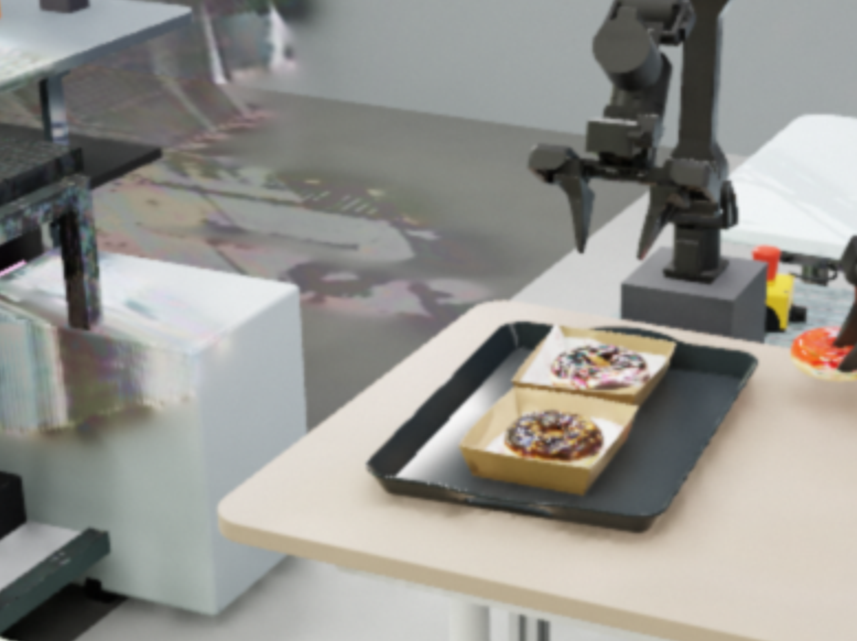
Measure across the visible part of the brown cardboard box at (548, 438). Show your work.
True size ≈ 14.1 cm
Edges: (471, 425), (616, 451)
Size in the image = √((616 − 471)² + (451 − 425)²) = 147 px
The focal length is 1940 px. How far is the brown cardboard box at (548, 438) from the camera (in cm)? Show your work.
Distance = focal length × true size / size in the image = 1940 × 14.1 / 147 = 186.1 cm
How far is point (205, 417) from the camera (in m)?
3.098
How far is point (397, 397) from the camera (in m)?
1.978
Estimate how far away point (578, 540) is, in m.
1.717
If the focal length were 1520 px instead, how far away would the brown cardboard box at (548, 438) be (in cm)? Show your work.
Distance = focal length × true size / size in the image = 1520 × 14.1 / 147 = 145.8 cm
